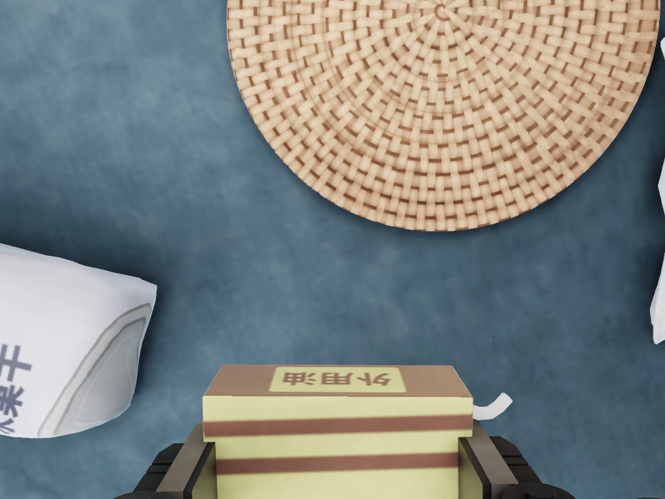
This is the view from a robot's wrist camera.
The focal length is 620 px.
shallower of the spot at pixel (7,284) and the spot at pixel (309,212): spot at pixel (7,284)
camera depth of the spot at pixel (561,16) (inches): 8.7
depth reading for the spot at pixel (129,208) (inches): 9.6
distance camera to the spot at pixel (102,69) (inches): 9.2
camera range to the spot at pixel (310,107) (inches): 9.0
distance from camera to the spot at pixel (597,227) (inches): 9.5
